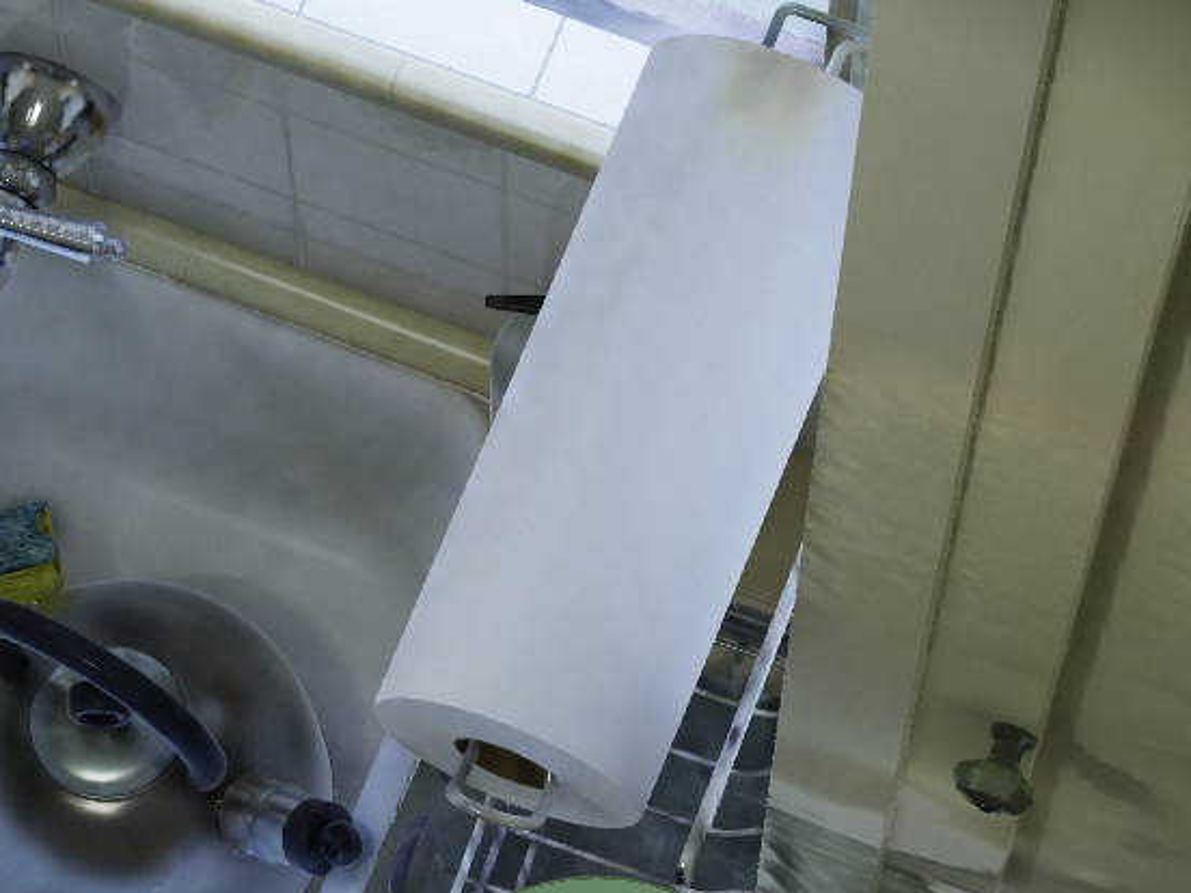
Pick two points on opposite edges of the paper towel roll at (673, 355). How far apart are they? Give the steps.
Real size ~ 30.1 cm
Edges: (493, 795), (796, 58)
Size in the image = sqrt((796 - 493)**2 + (795 - 58)**2) = 797 px
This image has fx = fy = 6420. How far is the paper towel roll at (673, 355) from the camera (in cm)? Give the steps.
Distance = focal length * real size / size in the image = 6420 * 30.1 / 797 = 242.5 cm
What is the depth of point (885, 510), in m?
2.080
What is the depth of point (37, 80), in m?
2.951
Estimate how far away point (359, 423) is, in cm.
314.2
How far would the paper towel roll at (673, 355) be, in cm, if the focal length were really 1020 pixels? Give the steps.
Distance = focal length * real size / size in the image = 1020 * 30.1 / 797 = 38.5 cm
